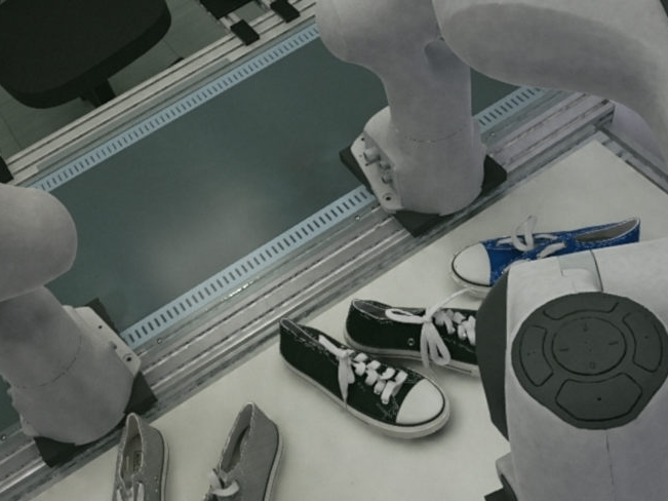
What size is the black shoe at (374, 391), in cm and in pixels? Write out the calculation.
Actual size ≈ 24.5 cm
Edge pixels: (279, 351), (445, 421)
Apparent size = √((445 − 279)² + (421 − 351)²) = 180 px
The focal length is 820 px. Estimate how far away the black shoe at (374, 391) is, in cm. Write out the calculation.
Distance = focal length × actual size ÷ apparent size = 820 × 24.5 ÷ 180 = 111.6 cm
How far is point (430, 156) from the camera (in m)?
1.132
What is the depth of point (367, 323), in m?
1.058
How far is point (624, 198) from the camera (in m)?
1.188
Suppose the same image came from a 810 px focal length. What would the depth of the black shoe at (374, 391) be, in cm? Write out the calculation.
Distance = focal length × actual size ÷ apparent size = 810 × 24.5 ÷ 180 = 110.2 cm
